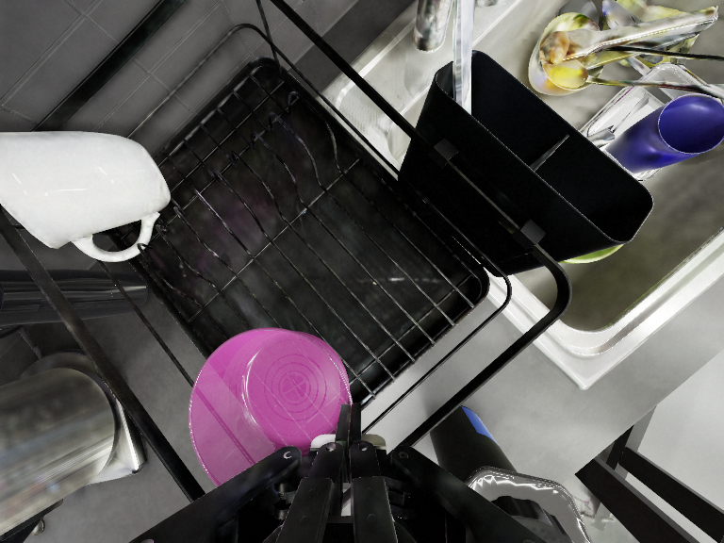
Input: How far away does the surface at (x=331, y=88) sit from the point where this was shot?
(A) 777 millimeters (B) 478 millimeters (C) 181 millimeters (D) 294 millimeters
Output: D
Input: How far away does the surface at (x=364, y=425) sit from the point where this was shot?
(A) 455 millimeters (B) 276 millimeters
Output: B
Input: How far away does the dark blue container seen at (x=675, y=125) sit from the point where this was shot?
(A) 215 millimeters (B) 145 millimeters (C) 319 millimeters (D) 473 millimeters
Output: C
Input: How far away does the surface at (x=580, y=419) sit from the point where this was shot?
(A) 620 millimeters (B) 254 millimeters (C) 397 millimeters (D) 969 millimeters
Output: B
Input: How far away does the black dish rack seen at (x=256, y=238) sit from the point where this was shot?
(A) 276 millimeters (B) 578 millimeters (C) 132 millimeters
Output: A
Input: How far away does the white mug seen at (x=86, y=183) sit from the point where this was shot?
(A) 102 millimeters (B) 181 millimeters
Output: B
